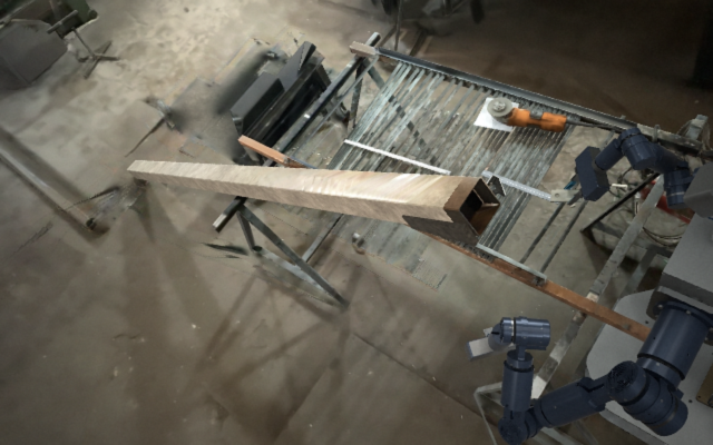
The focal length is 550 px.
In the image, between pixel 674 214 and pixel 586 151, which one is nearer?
pixel 586 151

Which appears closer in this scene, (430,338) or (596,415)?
(596,415)

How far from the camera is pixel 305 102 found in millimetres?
3282

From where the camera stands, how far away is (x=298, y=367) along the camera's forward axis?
2.81 m

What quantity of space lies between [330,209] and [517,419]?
817mm

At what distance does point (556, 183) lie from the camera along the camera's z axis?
291.5 cm

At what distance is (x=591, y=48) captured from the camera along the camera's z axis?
3.32 m

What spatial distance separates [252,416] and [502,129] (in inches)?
72.57

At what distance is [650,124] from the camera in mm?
2928

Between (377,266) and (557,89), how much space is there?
1.51 m

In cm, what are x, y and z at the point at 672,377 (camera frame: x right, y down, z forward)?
(68.2, 33.6, 117.9)

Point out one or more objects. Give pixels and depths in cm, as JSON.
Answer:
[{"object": "steel trestle", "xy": [243, 210], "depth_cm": 243.5}, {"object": "combination square", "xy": [492, 179], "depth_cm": 198.7}, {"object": "large rectangular metal tube", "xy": [427, 200], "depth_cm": 128.0}]

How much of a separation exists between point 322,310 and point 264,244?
2.048 feet

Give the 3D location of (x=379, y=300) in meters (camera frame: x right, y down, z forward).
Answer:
(0.120, 0.413, 2.871)

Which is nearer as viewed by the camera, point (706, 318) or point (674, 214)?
point (706, 318)

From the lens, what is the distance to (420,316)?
275.5cm

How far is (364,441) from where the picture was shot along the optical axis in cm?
252.0

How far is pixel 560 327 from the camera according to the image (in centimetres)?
251.6
